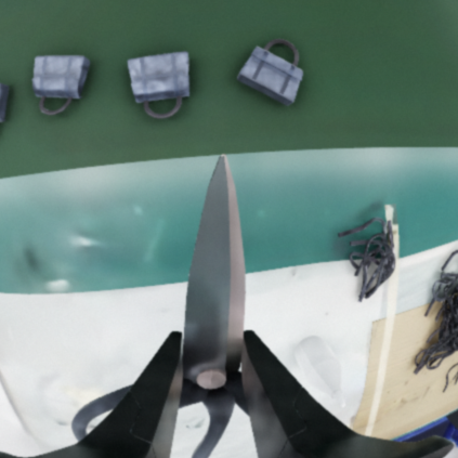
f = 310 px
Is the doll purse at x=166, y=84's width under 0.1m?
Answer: Yes
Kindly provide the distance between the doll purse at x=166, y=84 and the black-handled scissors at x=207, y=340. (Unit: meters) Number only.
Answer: 0.18
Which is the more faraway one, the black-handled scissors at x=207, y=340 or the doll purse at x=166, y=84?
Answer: doll purse
